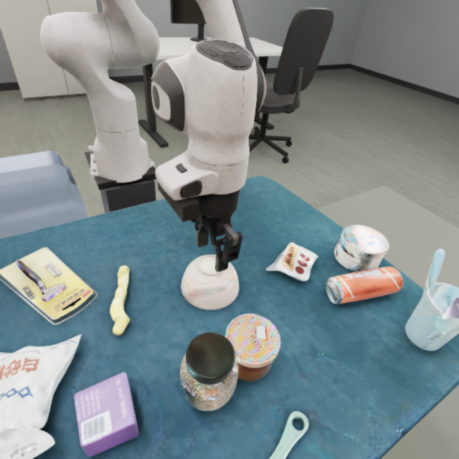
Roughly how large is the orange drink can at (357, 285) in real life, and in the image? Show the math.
Actual size ≈ 15.3 cm
Opposite edges: (326, 291), (402, 278)
Size in the image = √((402 - 326)² + (291 - 278)²) = 77 px
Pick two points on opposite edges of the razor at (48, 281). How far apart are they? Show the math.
Actual size ≈ 9.7 cm
Opposite edges: (29, 303), (65, 263)
Size in the image = √((65 - 29)² + (303 - 263)²) = 54 px
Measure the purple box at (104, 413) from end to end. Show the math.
Actual size ≈ 8.1 cm
Opposite edges: (93, 386), (118, 444)
Size in the image = √((118 - 93)² + (444 - 386)²) = 63 px
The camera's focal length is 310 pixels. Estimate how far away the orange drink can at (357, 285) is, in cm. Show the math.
Depth = focal length · actual size / size in the image = 310 · 15.3 / 77 = 61.6 cm
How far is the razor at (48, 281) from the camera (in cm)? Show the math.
Depth = focal length · actual size / size in the image = 310 · 9.7 / 54 = 55.7 cm
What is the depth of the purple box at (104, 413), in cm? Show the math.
Depth = focal length · actual size / size in the image = 310 · 8.1 / 63 = 39.9 cm
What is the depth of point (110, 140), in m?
0.808
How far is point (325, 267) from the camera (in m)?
0.698
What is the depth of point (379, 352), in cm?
54.6
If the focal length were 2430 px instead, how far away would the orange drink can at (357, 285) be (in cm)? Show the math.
Depth = focal length · actual size / size in the image = 2430 · 15.3 / 77 = 482.8 cm
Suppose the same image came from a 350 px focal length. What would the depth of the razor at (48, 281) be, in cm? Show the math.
Depth = focal length · actual size / size in the image = 350 · 9.7 / 54 = 62.9 cm
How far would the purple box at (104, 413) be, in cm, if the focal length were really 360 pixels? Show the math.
Depth = focal length · actual size / size in the image = 360 · 8.1 / 63 = 46.3 cm
